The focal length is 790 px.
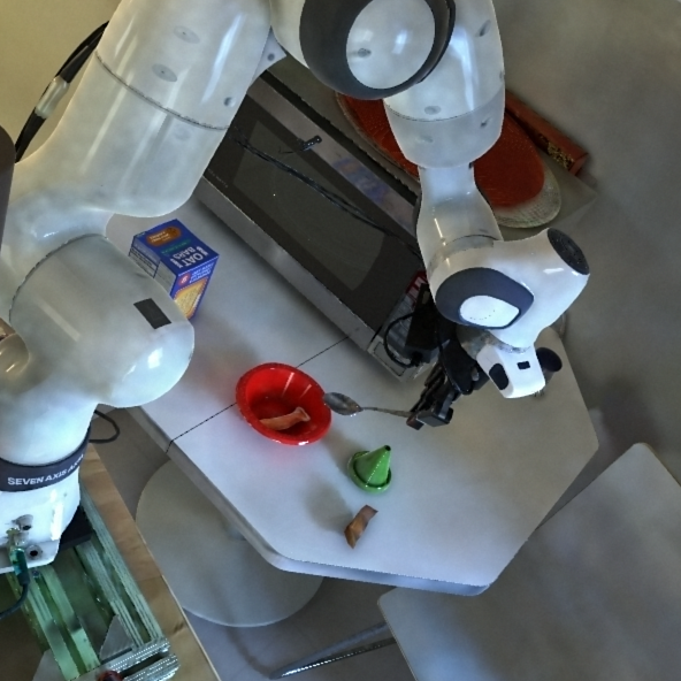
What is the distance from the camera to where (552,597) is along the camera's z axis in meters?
1.494

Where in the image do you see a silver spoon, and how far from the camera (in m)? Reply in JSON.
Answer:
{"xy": [333, 398], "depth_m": 1.143}

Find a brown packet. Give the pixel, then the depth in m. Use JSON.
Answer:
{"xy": [356, 525], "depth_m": 1.092}

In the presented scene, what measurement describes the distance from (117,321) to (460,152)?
0.335m

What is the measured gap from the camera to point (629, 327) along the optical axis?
1.577 m

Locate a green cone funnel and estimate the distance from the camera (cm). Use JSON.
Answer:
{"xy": [372, 464], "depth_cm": 115.7}

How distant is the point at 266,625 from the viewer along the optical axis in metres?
1.749

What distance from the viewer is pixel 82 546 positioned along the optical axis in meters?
0.890

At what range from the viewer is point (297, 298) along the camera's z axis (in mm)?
1408

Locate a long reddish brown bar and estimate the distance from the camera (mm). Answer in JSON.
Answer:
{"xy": [573, 155], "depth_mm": 1489}

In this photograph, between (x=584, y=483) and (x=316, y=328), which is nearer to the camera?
(x=316, y=328)

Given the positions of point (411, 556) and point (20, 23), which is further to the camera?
point (20, 23)

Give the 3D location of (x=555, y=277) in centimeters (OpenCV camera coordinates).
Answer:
(23.8, -7.0, 87.6)

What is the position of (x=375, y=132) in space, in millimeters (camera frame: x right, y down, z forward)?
(56, -329, 1253)

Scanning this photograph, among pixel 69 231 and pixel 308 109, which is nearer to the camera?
pixel 69 231

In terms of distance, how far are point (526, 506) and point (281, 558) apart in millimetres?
453

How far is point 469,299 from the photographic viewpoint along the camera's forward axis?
34.05 inches

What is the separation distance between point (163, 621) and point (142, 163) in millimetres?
568

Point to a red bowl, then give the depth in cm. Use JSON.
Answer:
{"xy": [258, 400], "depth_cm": 120.2}

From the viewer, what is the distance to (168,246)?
45.64 inches

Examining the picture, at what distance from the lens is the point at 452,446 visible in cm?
131.1

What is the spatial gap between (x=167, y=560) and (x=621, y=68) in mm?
1357
